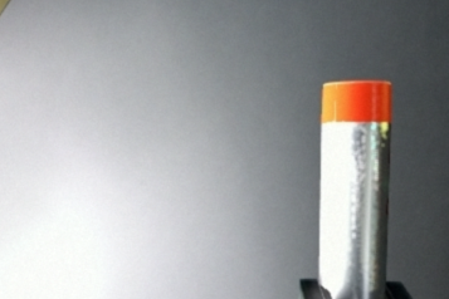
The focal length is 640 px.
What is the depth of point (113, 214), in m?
0.354
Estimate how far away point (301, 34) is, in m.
0.296
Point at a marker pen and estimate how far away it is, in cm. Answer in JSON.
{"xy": [369, 118], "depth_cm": 14.8}
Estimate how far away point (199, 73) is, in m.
0.319
